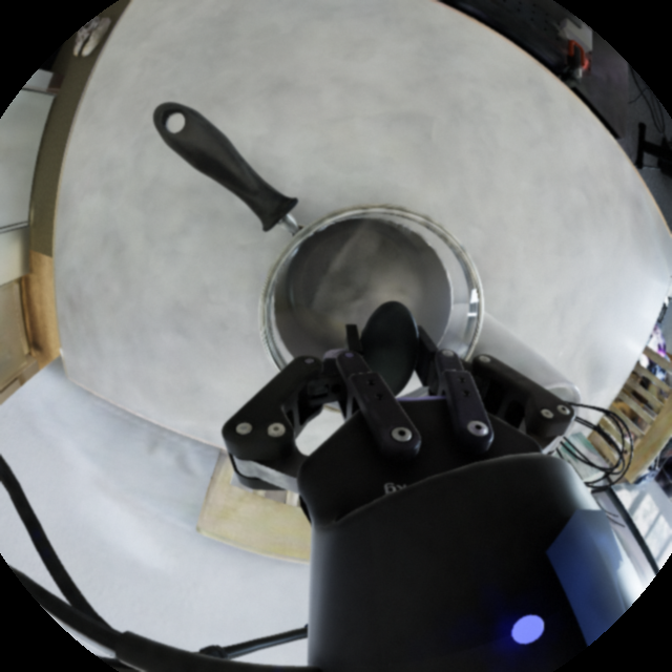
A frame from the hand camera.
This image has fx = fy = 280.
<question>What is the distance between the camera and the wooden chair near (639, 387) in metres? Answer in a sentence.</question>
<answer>The wooden chair near (639, 387) sits about 0.531 m away.</answer>
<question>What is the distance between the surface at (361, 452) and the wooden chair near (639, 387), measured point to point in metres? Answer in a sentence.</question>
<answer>That's roughly 1.171 m.</answer>
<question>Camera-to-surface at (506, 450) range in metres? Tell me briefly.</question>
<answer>Looks like 0.071 m.</answer>
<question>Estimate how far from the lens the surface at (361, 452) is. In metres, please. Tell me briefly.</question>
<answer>Somewhere near 0.076 m.</answer>
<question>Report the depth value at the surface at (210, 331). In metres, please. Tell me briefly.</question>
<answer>Estimated at 0.329 m.</answer>
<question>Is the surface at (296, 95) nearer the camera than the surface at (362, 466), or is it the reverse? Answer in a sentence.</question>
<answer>Pretty sure it's the surface at (362, 466).</answer>
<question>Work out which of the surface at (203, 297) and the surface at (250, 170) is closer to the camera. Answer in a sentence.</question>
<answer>That would be the surface at (250, 170).</answer>
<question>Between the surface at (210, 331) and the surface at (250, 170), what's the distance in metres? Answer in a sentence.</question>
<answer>I get 0.220 m.</answer>
